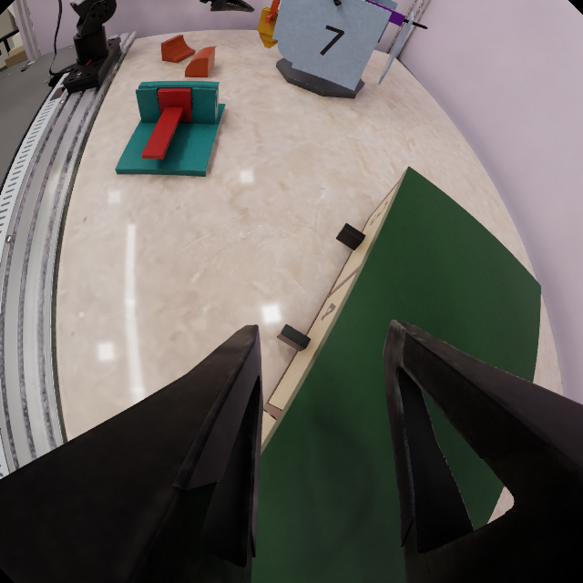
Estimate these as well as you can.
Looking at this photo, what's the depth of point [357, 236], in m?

0.245 m.

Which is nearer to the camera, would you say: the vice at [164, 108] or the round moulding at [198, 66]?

The vice.

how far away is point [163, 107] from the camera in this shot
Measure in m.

0.258 m.

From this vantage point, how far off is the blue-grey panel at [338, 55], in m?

0.286 m.

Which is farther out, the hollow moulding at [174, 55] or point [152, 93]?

The hollow moulding at [174, 55].

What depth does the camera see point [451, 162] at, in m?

0.404 m.

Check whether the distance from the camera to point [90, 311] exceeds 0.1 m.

Yes.

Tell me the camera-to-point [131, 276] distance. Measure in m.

0.228 m.

